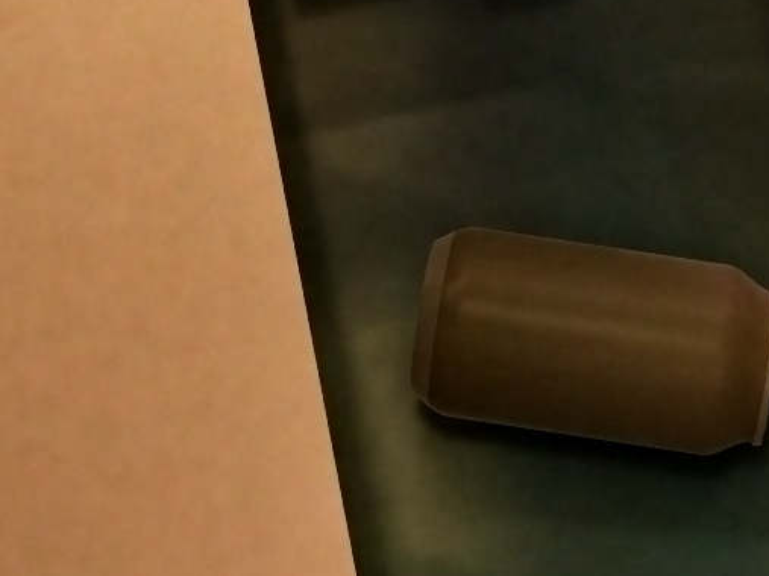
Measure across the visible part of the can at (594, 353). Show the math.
True span ≈ 6.5 cm
Edges: (582, 436), (611, 247)
Apparent span = √((611 - 582)² + (436 - 247)²) = 191 px
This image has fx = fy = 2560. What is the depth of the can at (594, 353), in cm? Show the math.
Distance = focal length · true span / apparent span = 2560 · 6.5 / 191 = 87.1 cm
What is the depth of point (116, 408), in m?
0.673
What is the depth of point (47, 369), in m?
0.678
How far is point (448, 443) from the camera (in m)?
0.901
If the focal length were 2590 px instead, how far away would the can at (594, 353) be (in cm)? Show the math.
Distance = focal length · true span / apparent span = 2590 · 6.5 / 191 = 88.1 cm
